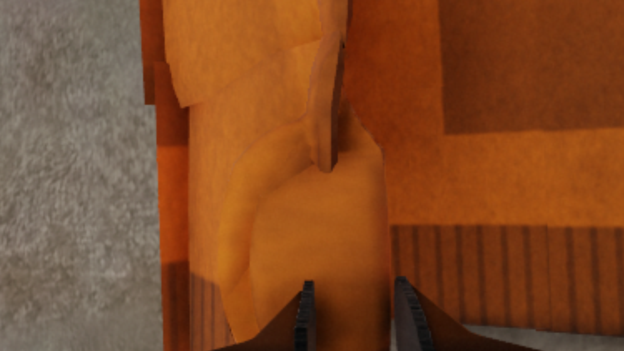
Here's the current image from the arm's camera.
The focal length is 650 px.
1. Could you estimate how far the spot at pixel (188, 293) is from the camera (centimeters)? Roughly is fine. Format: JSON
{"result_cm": 17}
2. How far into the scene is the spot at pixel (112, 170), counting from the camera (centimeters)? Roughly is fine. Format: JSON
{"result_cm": 28}
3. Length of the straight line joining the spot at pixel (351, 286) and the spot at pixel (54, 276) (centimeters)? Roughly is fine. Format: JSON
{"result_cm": 24}
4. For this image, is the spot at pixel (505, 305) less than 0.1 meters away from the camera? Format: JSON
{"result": false}
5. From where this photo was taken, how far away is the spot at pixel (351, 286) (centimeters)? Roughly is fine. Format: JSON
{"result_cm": 10}
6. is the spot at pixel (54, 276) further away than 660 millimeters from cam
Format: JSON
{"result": false}
